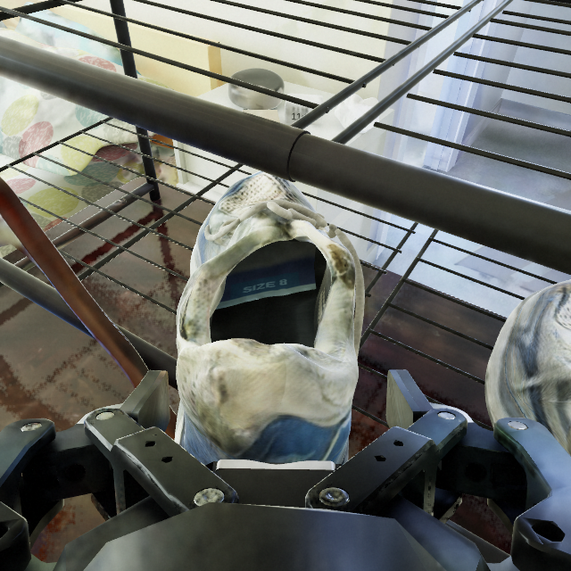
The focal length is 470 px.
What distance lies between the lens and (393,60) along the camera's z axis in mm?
203

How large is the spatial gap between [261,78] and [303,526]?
1.273m

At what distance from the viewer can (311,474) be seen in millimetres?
114

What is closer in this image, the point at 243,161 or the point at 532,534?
the point at 532,534

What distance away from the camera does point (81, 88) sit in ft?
0.558

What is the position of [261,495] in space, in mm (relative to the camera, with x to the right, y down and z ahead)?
(-5, 47, 105)

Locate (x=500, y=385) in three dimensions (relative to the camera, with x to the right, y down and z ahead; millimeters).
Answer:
(121, 57, 264)

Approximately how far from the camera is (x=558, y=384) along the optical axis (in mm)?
223

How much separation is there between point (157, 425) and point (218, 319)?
116mm

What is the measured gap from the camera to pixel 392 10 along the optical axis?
1.089m

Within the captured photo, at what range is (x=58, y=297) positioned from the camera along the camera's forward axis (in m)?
0.326

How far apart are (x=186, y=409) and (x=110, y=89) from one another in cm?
12.3

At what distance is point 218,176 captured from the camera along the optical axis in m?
1.202

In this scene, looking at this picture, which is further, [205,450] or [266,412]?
[205,450]

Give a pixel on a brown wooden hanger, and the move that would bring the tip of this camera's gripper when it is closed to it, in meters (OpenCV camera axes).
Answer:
(13, 218), offset (-0.143, -0.076, 0.056)

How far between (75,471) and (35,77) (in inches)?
5.73

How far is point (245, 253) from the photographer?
0.731 feet

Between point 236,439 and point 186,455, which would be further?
point 236,439

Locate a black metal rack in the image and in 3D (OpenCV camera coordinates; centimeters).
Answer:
(328, 169), at (1.2, -3.3, 13.2)
